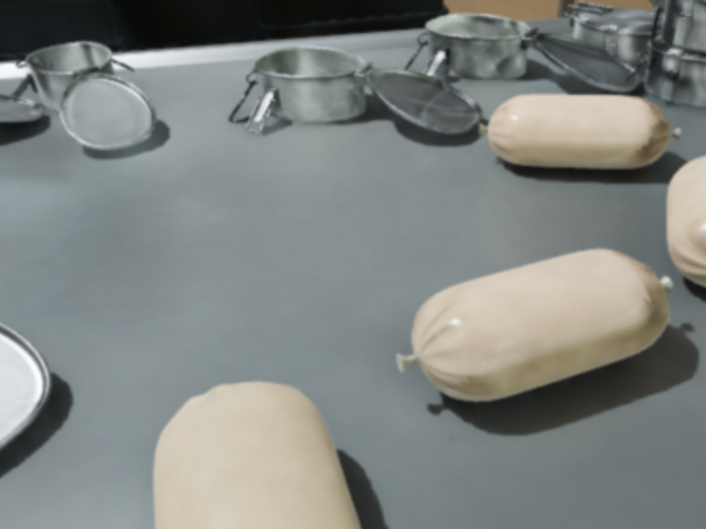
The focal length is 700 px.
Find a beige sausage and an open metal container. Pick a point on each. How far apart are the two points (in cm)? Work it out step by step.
Beige sausage: at (468, 324), depth ≈ 45.2 cm
Open metal container: at (493, 38), depth ≈ 98.8 cm
Gap in the image plane ≈ 38.5 cm
Depth gap = 98.8 − 45.2 = 53.6 cm
Distance = √(gap in the image plane² + depth gap²) = √(38.5² + 53.6²) = 66.0 cm
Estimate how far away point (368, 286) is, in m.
0.613
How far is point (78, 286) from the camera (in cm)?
63.5
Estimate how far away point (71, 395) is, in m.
0.518
